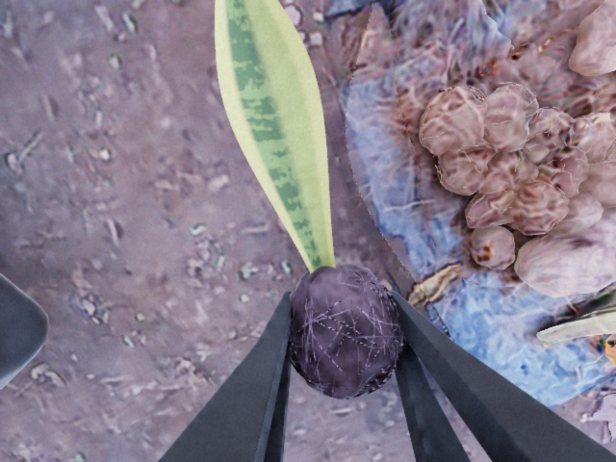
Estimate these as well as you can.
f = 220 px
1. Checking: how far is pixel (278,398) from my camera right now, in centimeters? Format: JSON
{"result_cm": 8}
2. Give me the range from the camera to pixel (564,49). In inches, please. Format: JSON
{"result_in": 6}
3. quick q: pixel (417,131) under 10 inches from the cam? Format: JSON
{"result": true}
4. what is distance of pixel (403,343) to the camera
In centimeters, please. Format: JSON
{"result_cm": 9}
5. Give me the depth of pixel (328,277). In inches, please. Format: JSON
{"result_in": 3}
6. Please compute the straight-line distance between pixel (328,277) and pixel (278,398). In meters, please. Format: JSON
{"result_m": 0.04}
